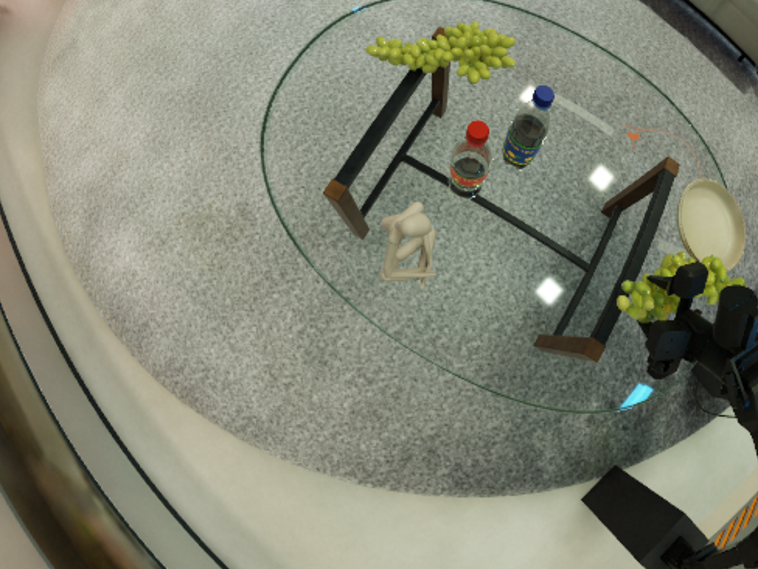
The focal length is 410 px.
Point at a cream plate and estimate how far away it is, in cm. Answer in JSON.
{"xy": [716, 219], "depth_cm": 62.4}
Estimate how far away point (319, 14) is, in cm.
130.3
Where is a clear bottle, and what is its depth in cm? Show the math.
Location: (469, 168)
Edges: (450, 164), (487, 172)
Size in the image = √((487 − 450)² + (172 − 164)²) = 38 px
True size ≈ 5.6 cm
Depth = focal length × true size ÷ size in the image = 410 × 5.6 ÷ 38 = 60.4 cm
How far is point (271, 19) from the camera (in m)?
1.335
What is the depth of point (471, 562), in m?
0.927
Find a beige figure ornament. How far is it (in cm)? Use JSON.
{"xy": [418, 227], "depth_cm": 52.0}
